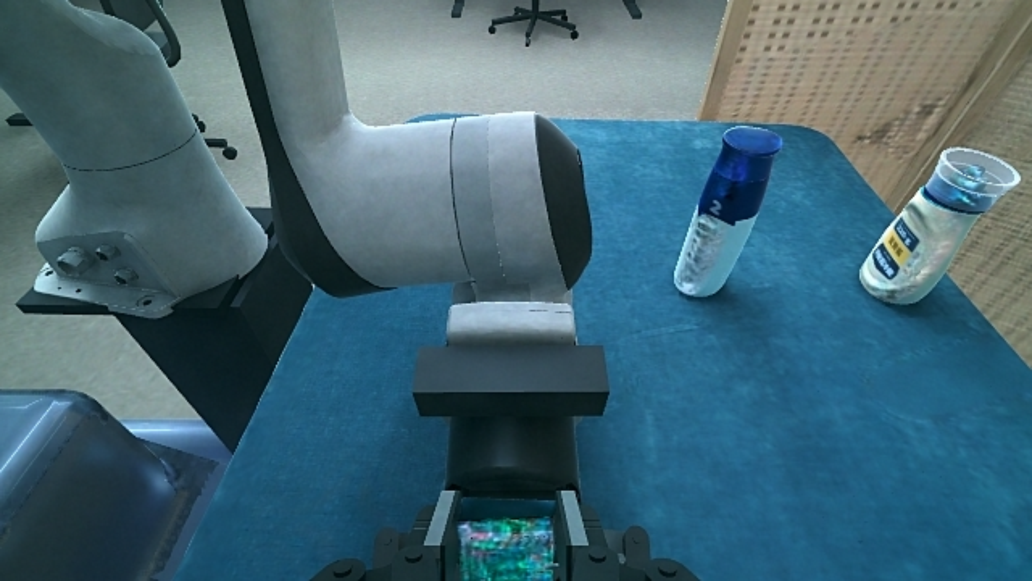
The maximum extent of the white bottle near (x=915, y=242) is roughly 10.6 centimeters.
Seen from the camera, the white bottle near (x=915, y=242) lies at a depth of 46.1 centimeters.
